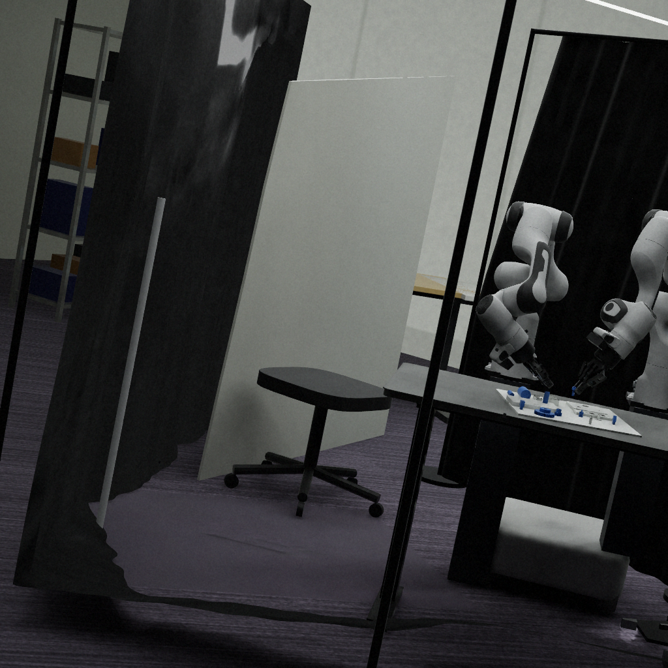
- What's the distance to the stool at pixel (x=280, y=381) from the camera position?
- 5.54 m
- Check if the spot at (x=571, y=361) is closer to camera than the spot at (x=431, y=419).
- no
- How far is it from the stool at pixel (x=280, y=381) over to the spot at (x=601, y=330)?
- 1.54 m
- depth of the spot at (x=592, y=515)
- 5.78 m
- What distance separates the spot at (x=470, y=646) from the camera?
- 4.38 m
